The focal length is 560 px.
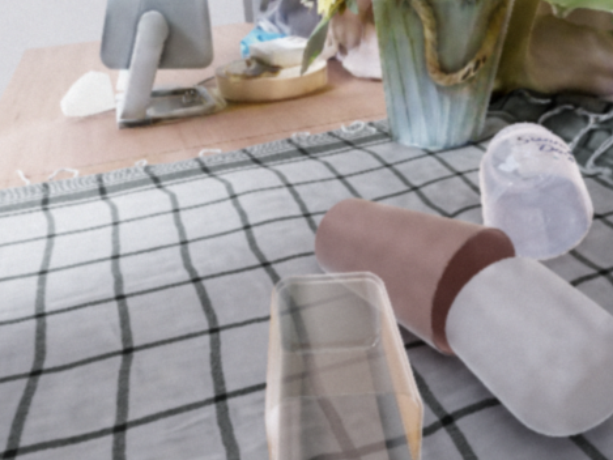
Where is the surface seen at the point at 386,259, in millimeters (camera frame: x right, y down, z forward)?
(45, 17, 318)

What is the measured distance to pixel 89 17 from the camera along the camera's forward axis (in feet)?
6.464

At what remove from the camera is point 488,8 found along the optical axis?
528 mm

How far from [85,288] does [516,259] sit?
29.7cm

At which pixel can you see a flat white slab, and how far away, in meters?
(92, 92), 0.803 meters

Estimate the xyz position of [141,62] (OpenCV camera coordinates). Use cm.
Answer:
(-21.5, -21.9, 72.0)

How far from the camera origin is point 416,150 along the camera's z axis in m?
0.607

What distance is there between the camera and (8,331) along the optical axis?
0.366 meters

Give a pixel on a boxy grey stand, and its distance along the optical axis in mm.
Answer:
[143,30], 703 mm

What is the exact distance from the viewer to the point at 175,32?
2.376 feet

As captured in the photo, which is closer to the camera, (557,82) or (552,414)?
(552,414)

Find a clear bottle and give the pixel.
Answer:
[548,192]

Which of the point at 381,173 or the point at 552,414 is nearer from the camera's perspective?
the point at 552,414

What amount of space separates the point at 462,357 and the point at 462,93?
1.169 feet

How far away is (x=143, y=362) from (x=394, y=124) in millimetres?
403

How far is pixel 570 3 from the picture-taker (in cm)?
45.2

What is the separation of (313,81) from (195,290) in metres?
0.531

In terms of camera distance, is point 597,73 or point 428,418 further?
point 597,73

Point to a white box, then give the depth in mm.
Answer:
(276, 58), 844 mm

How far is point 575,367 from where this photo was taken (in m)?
0.237

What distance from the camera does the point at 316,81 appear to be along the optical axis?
0.854 meters

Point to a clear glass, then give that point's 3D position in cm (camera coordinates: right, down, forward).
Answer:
(377, 420), at (3.5, 9.6, 28.1)
